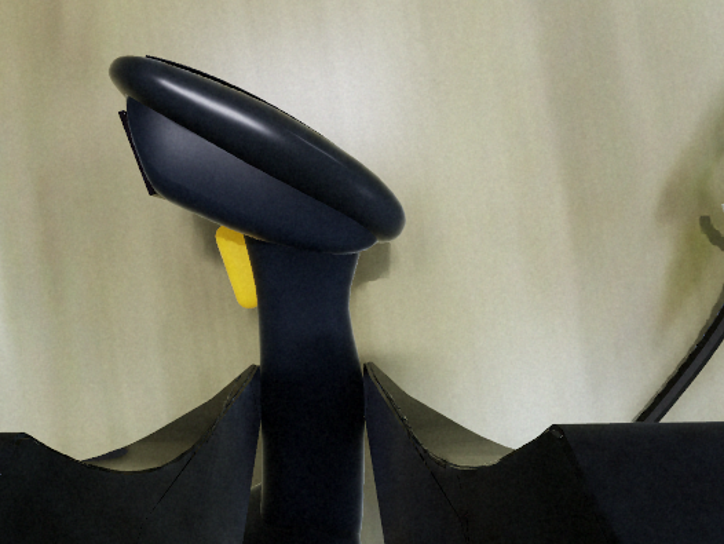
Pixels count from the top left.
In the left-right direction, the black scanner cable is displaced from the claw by 15.3 centimetres right.
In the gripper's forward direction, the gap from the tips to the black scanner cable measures 2.1 centimetres.
